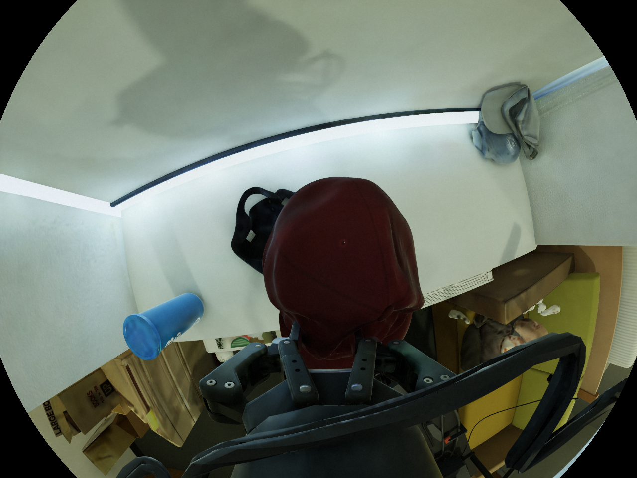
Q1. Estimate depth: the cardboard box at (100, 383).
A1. about 459 millimetres

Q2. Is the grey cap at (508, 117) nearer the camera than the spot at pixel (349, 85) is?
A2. no

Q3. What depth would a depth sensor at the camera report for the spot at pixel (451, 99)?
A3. about 429 millimetres

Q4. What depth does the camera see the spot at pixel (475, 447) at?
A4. about 920 millimetres

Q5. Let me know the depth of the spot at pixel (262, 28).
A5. about 163 millimetres

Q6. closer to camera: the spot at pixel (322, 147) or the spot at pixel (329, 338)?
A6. the spot at pixel (329, 338)

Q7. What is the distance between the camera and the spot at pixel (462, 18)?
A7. about 157 millimetres

